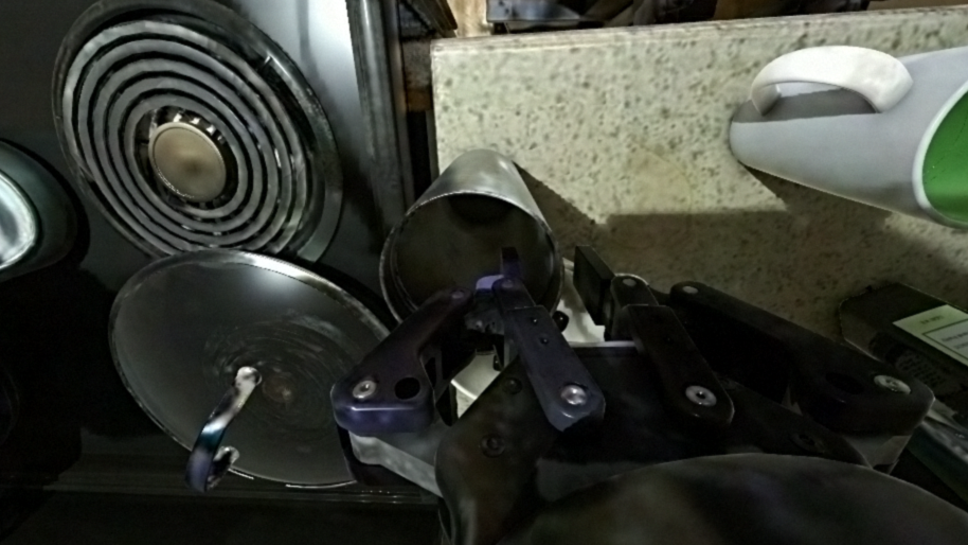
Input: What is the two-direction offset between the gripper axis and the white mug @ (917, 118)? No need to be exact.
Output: right: 17 cm, then up: 7 cm
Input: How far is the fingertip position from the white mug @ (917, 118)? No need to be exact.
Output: 18 cm
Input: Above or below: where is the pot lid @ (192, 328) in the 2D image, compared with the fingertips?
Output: below
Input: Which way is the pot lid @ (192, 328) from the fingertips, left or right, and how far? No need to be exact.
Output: left: 27 cm
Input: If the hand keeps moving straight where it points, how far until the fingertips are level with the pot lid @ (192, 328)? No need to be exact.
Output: 8 cm
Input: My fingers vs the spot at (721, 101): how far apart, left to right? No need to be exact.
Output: right: 17 cm
